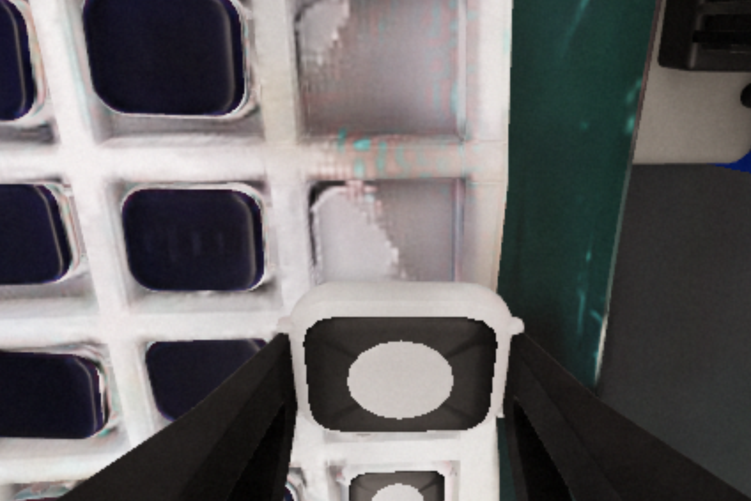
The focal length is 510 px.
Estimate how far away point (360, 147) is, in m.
0.156
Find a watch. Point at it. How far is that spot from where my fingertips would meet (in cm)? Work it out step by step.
Where the fingertips would meet: at (401, 350), depth: about 11.2 cm
Watch: at (438, 358), depth: about 10.0 cm
Forward = object depth - fingertip depth = 10.0 - 11.2 = -1.2 cm
Right of the fingertips: about 0.8 cm
Down from the fingertips: about -0.2 cm
Distance = sqrt(forward^2 + right^2 + down^2) = sqrt((-1.2)^2 + 0.8^2 + (-0.2)^2) = 1.5 cm
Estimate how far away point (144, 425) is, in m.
0.185
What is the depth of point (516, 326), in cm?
10.0
